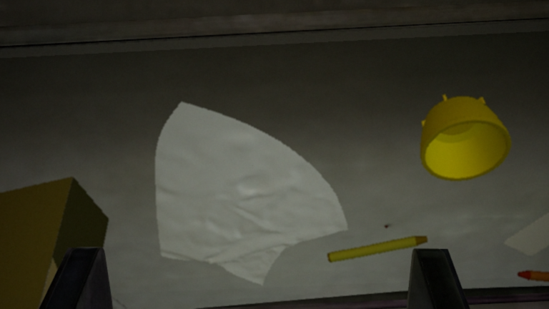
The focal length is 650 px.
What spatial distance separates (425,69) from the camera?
14.41 inches

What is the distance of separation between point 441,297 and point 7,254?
0.733 ft

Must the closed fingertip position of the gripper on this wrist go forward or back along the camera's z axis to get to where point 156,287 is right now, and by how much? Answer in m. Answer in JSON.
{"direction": "forward", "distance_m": 0.120}

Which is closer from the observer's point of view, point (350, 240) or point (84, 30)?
point (350, 240)

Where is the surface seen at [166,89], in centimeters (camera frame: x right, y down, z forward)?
(-6.0, -3.6, 36.4)

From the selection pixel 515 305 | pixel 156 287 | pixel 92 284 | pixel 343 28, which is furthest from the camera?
pixel 343 28

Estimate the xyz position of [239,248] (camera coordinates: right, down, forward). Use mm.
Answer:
(-16, 41, 288)

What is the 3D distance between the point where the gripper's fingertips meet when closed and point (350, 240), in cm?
13.8

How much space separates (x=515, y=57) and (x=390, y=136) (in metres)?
0.10

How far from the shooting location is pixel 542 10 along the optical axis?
1.288 feet

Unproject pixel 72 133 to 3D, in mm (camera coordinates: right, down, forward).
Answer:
(-106, -11, 344)

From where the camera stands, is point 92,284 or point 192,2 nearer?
point 92,284

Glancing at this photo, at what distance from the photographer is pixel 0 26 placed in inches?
15.92

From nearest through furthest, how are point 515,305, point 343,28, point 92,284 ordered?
point 92,284 < point 515,305 < point 343,28

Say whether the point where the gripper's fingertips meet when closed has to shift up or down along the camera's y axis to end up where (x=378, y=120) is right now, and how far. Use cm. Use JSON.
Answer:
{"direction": "up", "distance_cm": 4.3}

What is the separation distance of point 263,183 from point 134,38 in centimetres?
14.3

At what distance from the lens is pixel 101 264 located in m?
0.14

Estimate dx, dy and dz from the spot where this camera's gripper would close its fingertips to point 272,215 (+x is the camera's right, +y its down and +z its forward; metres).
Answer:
(0.003, 0.003, 0.143)

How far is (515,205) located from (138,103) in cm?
20.1

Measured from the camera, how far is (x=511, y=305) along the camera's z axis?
25.4 centimetres

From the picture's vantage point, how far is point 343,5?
398 millimetres

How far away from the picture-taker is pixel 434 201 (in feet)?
0.99

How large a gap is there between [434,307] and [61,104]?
283mm

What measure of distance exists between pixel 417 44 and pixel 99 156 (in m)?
0.19

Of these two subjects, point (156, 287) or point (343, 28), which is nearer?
point (156, 287)

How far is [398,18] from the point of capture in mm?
394

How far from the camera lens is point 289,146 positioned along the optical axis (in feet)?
1.08
